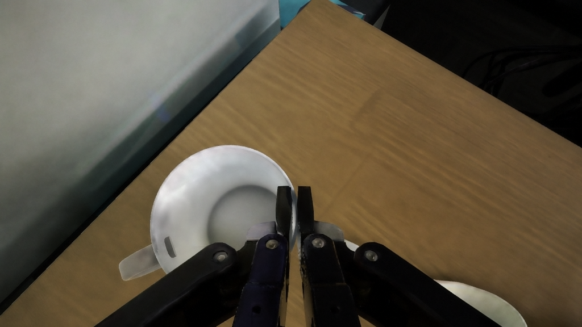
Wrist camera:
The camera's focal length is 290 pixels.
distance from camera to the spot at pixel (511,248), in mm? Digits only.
230
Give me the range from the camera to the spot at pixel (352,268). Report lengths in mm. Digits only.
103
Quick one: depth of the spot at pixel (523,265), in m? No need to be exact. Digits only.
0.23
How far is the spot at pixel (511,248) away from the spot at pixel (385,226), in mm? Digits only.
100
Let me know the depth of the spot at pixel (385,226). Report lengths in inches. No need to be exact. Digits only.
9
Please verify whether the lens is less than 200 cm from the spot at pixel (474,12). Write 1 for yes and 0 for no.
1
